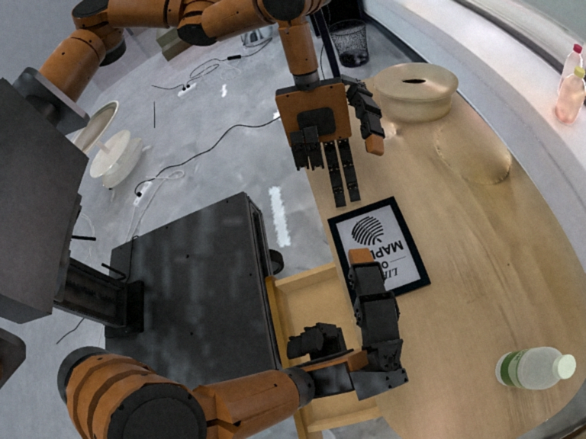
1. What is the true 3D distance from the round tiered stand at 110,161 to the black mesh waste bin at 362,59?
About 185.8 cm.
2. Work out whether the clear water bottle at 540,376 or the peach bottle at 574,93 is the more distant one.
The peach bottle.
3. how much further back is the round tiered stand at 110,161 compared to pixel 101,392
About 158.6 cm.
